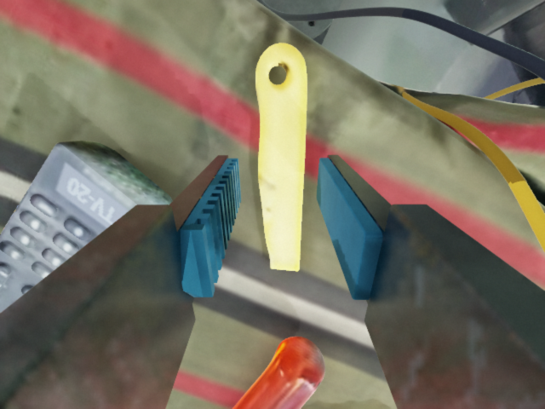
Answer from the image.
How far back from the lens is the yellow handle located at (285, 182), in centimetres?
About 9.7cm.

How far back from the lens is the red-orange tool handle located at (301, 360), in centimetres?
About 10.2cm.

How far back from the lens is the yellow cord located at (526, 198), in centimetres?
About 8.0cm.

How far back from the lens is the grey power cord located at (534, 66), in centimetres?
About 13.8cm.

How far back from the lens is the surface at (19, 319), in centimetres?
About 2.0cm.

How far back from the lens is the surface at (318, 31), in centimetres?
About 39.4cm.

